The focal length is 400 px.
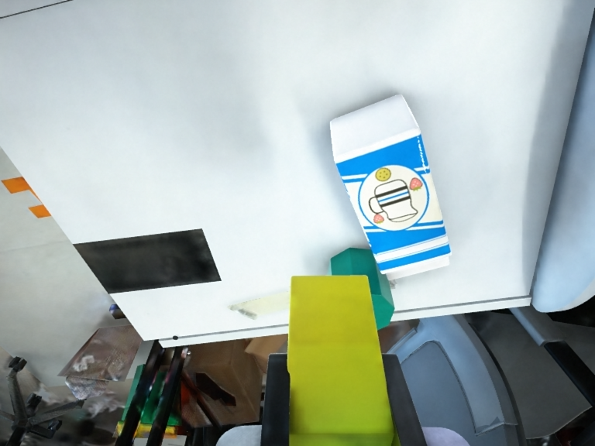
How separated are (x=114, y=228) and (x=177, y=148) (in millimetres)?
77

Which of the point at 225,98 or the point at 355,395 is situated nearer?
the point at 355,395

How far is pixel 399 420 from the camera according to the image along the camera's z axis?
106 millimetres

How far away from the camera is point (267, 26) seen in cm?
17.8

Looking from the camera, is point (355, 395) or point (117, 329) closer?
point (355, 395)

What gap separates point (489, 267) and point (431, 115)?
0.407 ft

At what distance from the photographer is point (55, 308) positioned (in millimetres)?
1594

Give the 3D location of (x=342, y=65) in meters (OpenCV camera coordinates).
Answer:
(0.021, -0.074, 0.188)

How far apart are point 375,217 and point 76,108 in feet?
0.527

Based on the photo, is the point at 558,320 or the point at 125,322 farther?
the point at 125,322

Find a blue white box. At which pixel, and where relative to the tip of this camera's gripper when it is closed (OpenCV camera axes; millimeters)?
(360, 145), offset (16, -83, 39)

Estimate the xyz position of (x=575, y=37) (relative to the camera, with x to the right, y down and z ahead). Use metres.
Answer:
(0.125, -0.083, 0.179)

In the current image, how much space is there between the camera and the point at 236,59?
0.614ft

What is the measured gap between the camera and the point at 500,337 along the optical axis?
0.847 metres

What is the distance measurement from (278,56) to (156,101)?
0.216 feet

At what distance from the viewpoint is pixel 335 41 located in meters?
0.182

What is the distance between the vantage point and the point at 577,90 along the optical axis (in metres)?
0.196

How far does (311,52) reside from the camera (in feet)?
0.606
